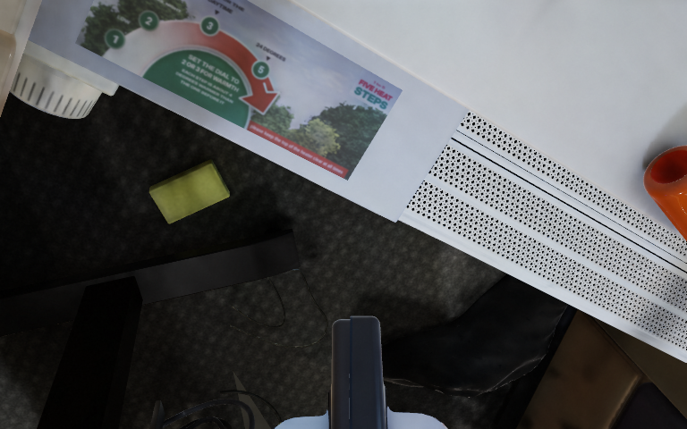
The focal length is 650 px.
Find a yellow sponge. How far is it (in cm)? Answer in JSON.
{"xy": [173, 199], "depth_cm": 108.8}
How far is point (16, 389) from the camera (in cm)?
121.3
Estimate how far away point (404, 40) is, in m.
0.273
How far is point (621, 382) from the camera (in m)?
1.076
